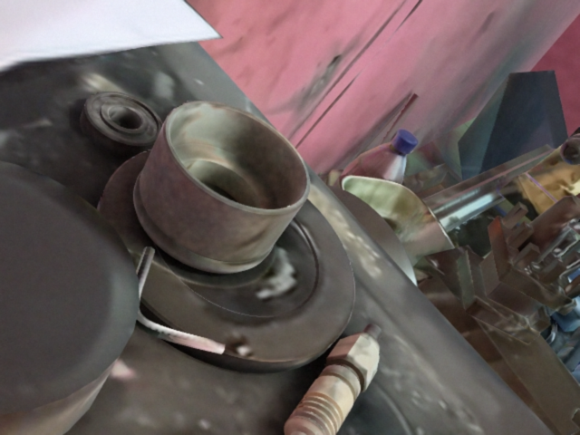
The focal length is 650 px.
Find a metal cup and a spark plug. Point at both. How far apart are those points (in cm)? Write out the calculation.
Metal cup: pixel (249, 172), depth ≈ 20.3 cm
Spark plug: pixel (357, 369), depth ≈ 17.8 cm
Offset across the image ≈ 6.4 cm
Depth offset = 20.3 - 17.8 = 2.5 cm
Distance = √(offset across the image² + depth offset²) = √(6.4² + 2.5²) = 6.9 cm
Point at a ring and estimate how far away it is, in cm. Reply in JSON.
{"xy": [99, 122], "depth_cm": 20.4}
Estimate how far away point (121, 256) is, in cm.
15.1
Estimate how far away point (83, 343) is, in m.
0.131
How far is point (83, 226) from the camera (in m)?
0.151
